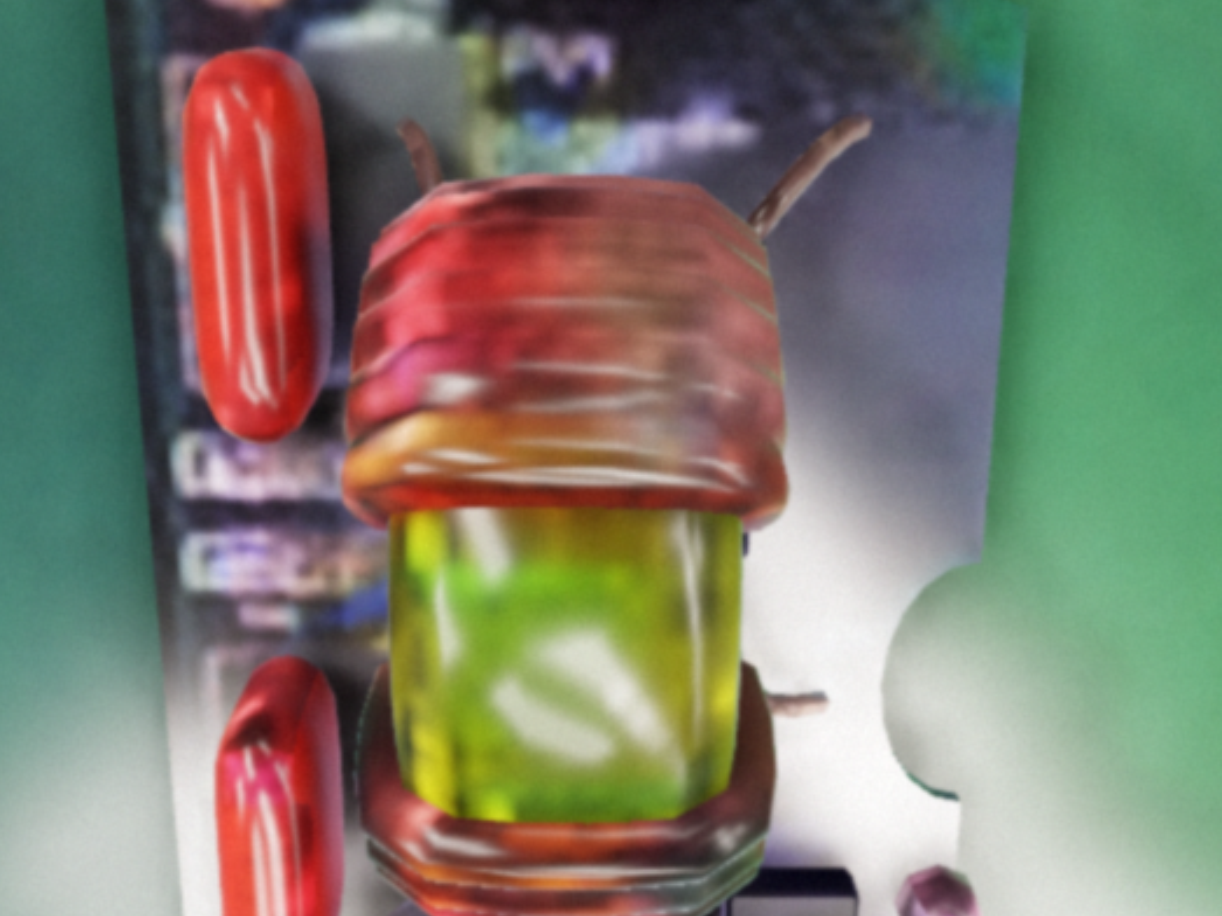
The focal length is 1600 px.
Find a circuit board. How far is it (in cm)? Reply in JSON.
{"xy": [487, 557], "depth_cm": 7.5}
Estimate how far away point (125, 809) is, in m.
0.131
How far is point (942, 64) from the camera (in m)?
0.108
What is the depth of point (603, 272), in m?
0.077
